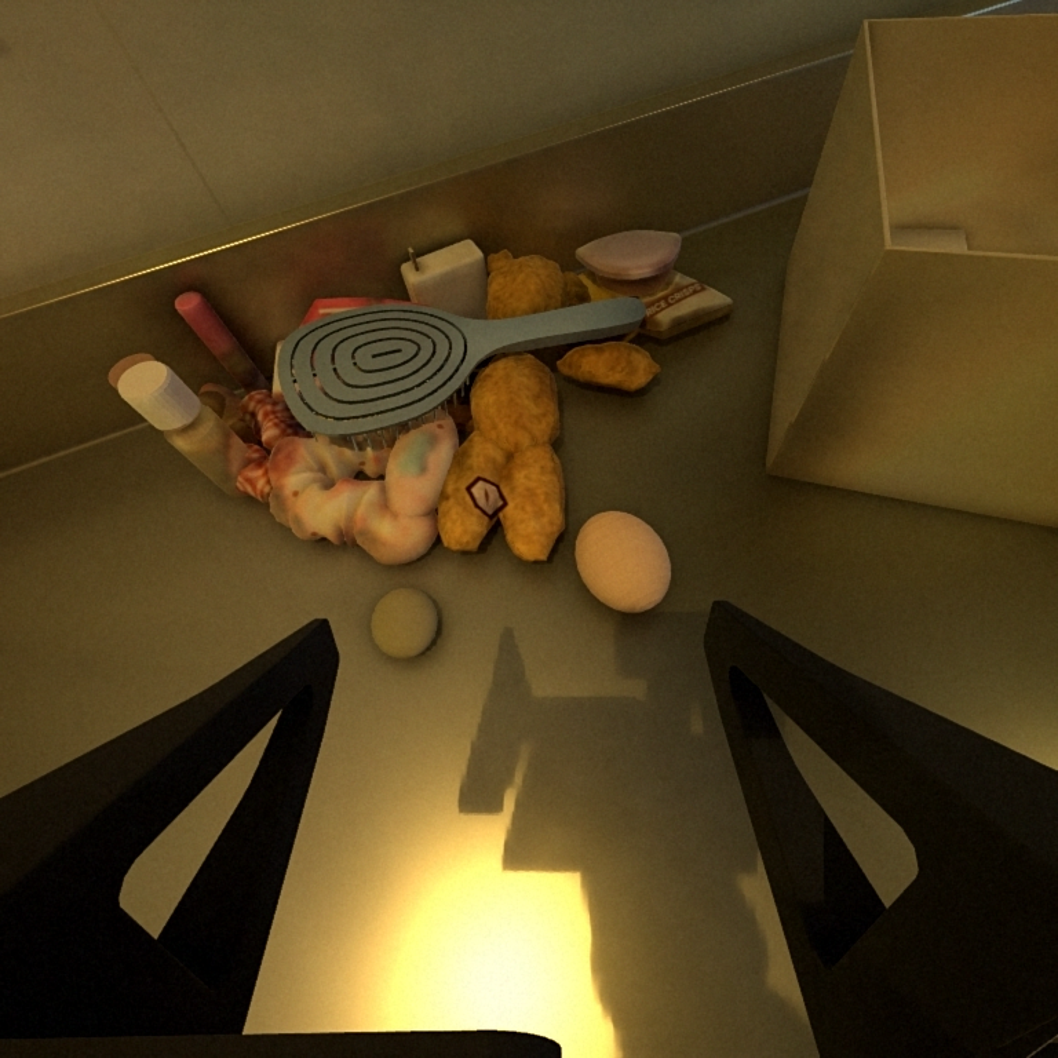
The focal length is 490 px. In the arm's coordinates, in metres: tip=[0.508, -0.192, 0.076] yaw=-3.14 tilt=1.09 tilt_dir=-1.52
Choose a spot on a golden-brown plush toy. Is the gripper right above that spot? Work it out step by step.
Golden-brown plush toy: pixel (522, 492)
Going straight down, the gripper lands at: (553, 721)
Offset right in the image ≈ -0.012 m
Offset up in the image ≈ 0.119 m
Image right, in the arm's axes = (cos(yaw), sin(yaw)) = (cos(-3.14), sin(-3.14)) = (-1.000, -0.002)
Image up, in the arm's axes = (-sin(yaw), cos(yaw)) = (0.002, -1.000)
Move = offset right * image right + offset up * image up = -0.012 * (-1.000, -0.002) + 0.119 * (0.002, -1.000) = (0.012, -0.119) m
Target = tip + move = (0.508, -0.192) + (0.012, -0.119) = (0.520, -0.311) m
Length of the move = sqrt(0.012^2 + (-0.119)^2) = 0.120 m
Lined up (within 0.02 m)? 0.120 >= 0.02, so no
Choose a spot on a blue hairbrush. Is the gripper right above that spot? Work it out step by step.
Blue hairbrush: pixel (380, 375)
Going straight down, the gripper lands at: (553, 721)
Offset right in the image ≈ -0.091 m
Offset up in the image ≈ 0.184 m
Image right, in the arm's axes = (cos(yaw), sin(yaw)) = (cos(-3.14), sin(-3.14)) = (-1.000, -0.002)
Image up, in the arm's axes = (-sin(yaw), cos(yaw)) = (0.002, -1.000)
Move = offset right * image right + offset up * image up = -0.091 * (-1.000, -0.002) + 0.184 * (0.002, -1.000) = (0.091, -0.184) m
Target = tip + move = (0.508, -0.192) + (0.091, -0.184) = (0.599, -0.376) m
Length of the move = sqrt(0.091^2 + (-0.184)^2) = 0.205 m
Lined up (within 0.02 m)? 0.205 >= 0.02, so no
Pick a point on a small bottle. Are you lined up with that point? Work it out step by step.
Small bottle: pixel (222, 458)
Going straight down, the gripper lands at: (553, 721)
Offset right in the image ≈ -0.195 m
Offset up in the image ≈ 0.151 m
Image right, in the arm's axes = (cos(yaw), sin(yaw)) = (cos(-3.14), sin(-3.14)) = (-1.000, -0.002)
Image up, in the arm's axes = (-sin(yaw), cos(yaw)) = (0.002, -1.000)
Move = offset right * image right + offset up * image up = -0.195 * (-1.000, -0.002) + 0.151 * (0.002, -1.000) = (0.195, -0.151) m
Target = tip + move = (0.508, -0.192) + (0.195, -0.151) = (0.703, -0.343) m
Length of the move = sqrt(0.195^2 + (-0.151)^2) = 0.247 m
Lined up (within 0.02 m)? 0.247 >= 0.02, so no
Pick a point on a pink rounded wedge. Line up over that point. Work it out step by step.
Pink rounded wedge: pixel (628, 255)
Going straight down, the gripper lands at: (553, 721)
Offset right in the image ≈ 0.067 m
Offset up in the image ≈ 0.304 m
Image right, in the arm's axes = (cos(yaw), sin(yaw)) = (cos(-3.14), sin(-3.14)) = (-1.000, -0.002)
Image up, in the arm's axes = (-sin(yaw), cos(yaw)) = (0.002, -1.000)
Move = offset right * image right + offset up * image up = 0.067 * (-1.000, -0.002) + 0.304 * (0.002, -1.000) = (-0.066, -0.304) m
Target = tip + move = (0.508, -0.192) + (-0.066, -0.304) = (0.442, -0.496) m
Length of the move = sqrt((-0.066)^2 + (-0.304)^2) = 0.311 m
Lined up before the move (within 0.02 m)? 0.311 >= 0.02, so no
